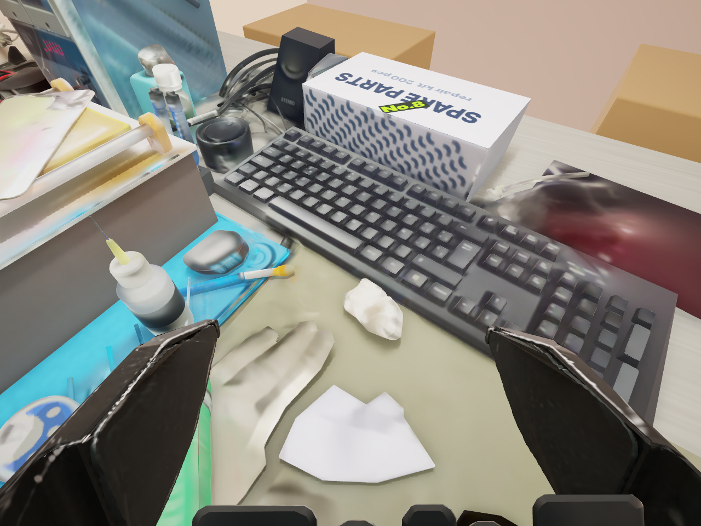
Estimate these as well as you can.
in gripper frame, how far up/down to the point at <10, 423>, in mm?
The gripper should go 131 millimetres down.
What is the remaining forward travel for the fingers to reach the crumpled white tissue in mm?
It's 150 millimetres.
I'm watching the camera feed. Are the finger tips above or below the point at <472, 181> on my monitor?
The finger tips appear below the point at <472, 181> in the image.
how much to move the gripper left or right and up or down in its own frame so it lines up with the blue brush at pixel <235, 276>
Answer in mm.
It's 103 millimetres left and 70 millimetres down.
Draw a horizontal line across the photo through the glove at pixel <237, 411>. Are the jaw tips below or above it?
The jaw tips appear above the glove at pixel <237, 411> in the photo.
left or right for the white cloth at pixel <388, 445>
Going by the photo, right.
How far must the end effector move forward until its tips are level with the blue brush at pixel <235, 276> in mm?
Around 200 millimetres forward.
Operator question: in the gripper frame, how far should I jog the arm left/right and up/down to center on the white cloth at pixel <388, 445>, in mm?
You'd move 26 millimetres right and 141 millimetres down.
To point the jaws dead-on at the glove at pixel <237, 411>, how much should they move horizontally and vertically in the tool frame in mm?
Roughly 79 millimetres left and 129 millimetres down.
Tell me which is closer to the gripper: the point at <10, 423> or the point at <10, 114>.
Looks like the point at <10, 423>.
